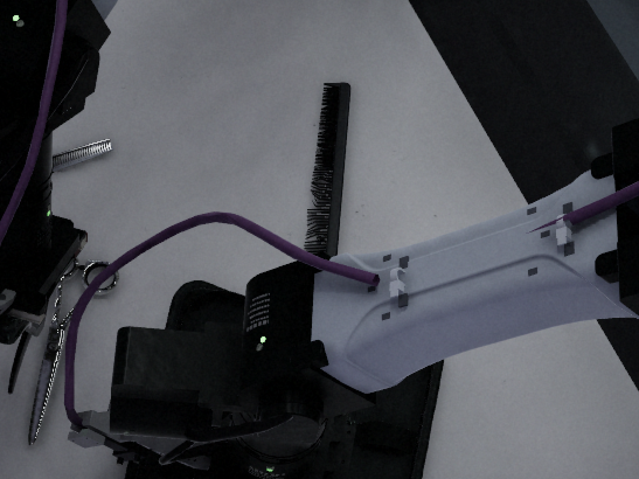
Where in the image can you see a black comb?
(330, 120)

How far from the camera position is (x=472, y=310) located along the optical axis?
0.784 metres

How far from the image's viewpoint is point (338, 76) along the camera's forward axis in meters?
1.280

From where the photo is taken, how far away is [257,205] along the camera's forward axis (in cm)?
122.5

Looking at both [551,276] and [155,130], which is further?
[155,130]

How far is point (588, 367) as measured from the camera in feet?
3.801

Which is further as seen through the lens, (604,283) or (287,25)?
(287,25)

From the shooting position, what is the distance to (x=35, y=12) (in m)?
0.887

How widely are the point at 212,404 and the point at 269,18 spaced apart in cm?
49.6

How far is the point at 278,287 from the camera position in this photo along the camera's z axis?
86.3 cm

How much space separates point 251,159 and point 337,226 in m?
0.090

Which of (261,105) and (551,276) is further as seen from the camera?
(261,105)

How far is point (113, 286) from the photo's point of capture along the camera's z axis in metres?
1.187

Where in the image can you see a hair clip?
[11,389]

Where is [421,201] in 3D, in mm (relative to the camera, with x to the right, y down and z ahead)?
(77, -29, 1225)

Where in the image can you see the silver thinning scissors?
(75, 158)

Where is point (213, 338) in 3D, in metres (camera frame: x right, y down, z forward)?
(-0.060, 0.056, 0.910)

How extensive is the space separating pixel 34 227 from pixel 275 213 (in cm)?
28.2

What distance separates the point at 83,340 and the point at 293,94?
26.1cm

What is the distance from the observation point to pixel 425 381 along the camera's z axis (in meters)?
1.150
